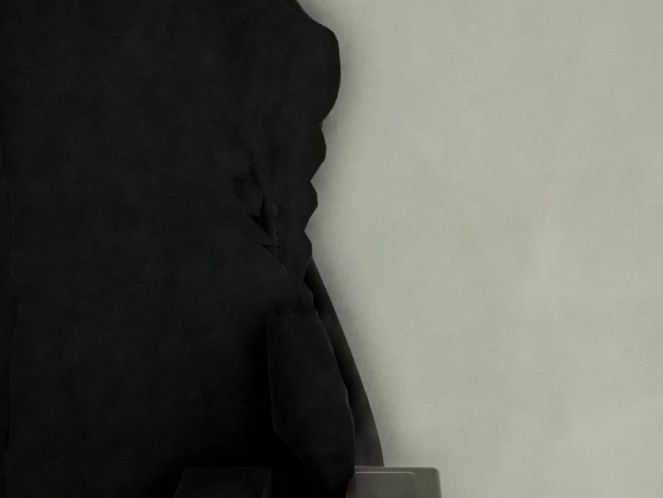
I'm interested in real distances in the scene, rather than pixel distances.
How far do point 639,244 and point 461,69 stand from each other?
0.032 metres

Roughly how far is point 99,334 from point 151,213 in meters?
0.011

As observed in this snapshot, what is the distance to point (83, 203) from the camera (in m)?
0.117

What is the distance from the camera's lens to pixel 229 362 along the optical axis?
0.123 m

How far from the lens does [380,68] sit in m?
0.146

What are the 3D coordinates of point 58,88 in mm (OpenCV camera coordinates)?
(-21, -13, 115)

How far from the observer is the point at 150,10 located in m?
0.117

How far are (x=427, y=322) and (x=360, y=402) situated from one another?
0.058 ft

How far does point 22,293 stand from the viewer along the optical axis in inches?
4.57

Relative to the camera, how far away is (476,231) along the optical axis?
0.509ft

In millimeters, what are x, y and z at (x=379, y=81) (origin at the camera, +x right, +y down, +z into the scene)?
(5, -17, 146)

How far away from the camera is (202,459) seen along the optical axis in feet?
0.405

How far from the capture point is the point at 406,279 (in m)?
0.153

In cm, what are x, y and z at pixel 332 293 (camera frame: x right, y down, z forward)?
(0.0, 0.5, 14.9)

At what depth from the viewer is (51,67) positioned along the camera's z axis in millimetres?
114

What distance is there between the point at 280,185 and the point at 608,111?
0.051 meters

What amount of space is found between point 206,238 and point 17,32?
22 mm
